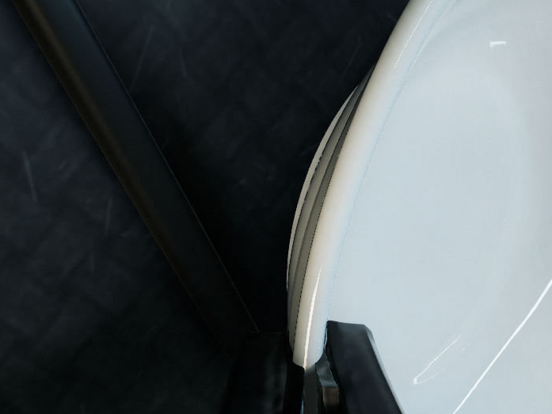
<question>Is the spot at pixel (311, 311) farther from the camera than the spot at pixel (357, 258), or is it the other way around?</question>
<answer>spot at pixel (357, 258)</answer>
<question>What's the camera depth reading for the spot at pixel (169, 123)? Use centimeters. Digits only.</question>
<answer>14.2</answer>
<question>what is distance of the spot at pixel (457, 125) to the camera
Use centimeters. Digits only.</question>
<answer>16.4</answer>
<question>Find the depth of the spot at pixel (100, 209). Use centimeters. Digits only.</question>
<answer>13.9</answer>
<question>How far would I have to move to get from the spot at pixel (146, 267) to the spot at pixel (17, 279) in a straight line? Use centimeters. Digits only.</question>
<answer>2.2</answer>
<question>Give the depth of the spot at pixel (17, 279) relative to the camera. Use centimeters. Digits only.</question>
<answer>13.4</answer>
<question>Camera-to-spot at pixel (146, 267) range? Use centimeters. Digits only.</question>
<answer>14.7</answer>
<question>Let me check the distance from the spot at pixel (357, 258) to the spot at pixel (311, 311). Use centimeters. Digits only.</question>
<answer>4.7</answer>
